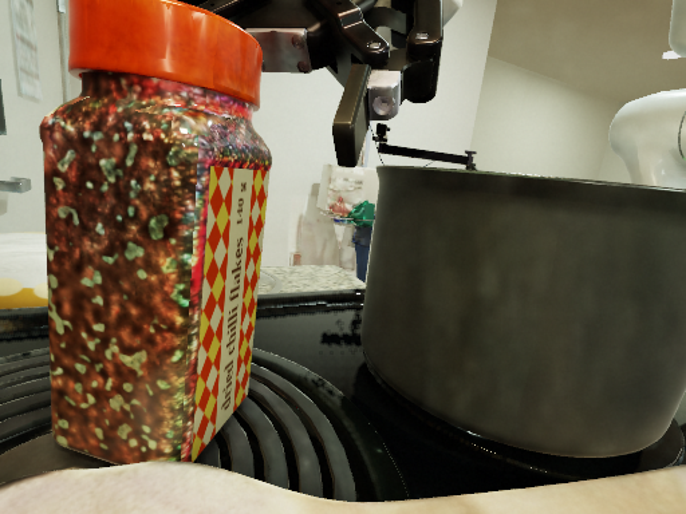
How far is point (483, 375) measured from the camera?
0.478 ft

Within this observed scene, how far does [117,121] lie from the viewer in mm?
98

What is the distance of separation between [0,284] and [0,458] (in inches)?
7.49

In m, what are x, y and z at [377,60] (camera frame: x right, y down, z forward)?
(0.013, -0.077, 0.141)

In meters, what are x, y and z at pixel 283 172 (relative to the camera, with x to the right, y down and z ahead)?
(-0.341, -0.487, 2.053)

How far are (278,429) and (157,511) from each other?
91mm

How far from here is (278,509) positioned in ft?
0.35

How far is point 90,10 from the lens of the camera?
0.09 m

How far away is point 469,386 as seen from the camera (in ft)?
0.49

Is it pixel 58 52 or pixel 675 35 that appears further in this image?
pixel 58 52

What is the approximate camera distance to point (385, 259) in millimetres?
182

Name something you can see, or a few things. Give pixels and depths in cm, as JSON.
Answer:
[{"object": "black pot", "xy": [448, 300], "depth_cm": 15.0}, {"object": "bottle", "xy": [140, 350], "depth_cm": 11.0}]

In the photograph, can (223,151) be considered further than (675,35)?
No

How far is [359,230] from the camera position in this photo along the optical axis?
203.5cm

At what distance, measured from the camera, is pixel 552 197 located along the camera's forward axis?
128 millimetres

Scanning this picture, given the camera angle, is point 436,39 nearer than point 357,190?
Yes

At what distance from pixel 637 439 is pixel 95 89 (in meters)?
0.23

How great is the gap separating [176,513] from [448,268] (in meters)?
0.12
